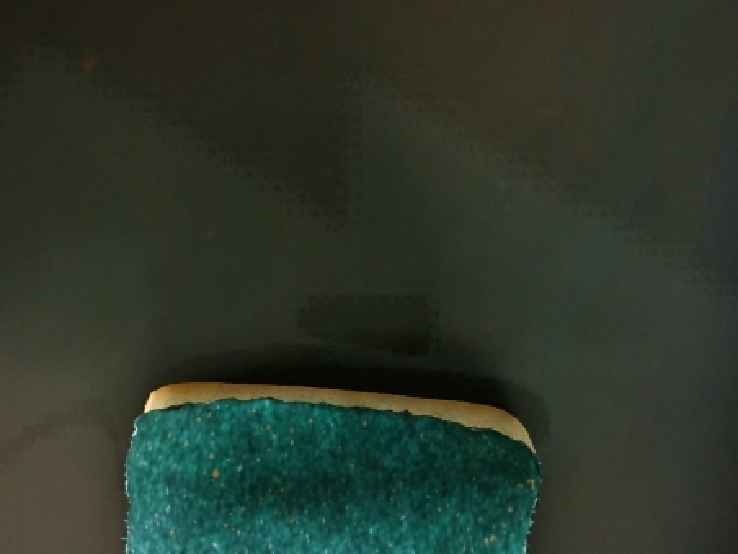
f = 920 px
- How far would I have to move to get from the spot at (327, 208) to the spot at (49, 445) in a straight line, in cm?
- About 5.5 cm.
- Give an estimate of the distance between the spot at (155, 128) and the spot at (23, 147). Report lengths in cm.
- Just about 2.1 cm.
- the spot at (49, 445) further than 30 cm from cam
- no
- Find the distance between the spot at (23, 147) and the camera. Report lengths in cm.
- Approximately 14.1 cm.
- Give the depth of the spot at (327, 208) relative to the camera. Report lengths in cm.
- Its depth is about 14.2 cm.
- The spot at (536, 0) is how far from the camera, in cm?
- Depth: 14.6 cm.
